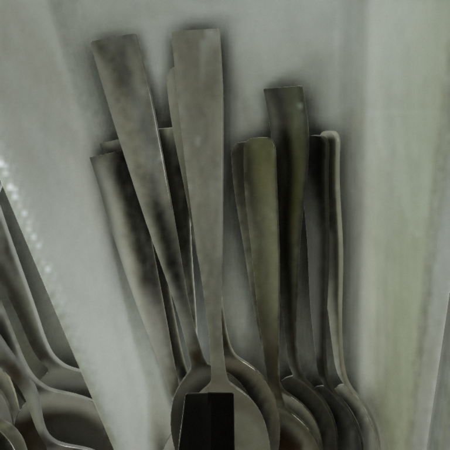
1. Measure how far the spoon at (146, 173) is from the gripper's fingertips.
Something like 8.2 cm.
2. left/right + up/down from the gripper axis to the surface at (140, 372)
The alignment correction needed for the surface at (140, 372) in the gripper frame is 3.4 cm left and 4.1 cm down.
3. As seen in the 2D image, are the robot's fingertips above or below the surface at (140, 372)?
In the 2D image, the robot's fingertips are below the surface at (140, 372).
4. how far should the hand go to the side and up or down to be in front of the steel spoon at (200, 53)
The move is 0.4 cm left and 9.1 cm up.
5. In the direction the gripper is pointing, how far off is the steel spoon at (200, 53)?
The steel spoon at (200, 53): 6.5 cm.
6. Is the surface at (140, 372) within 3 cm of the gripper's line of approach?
no
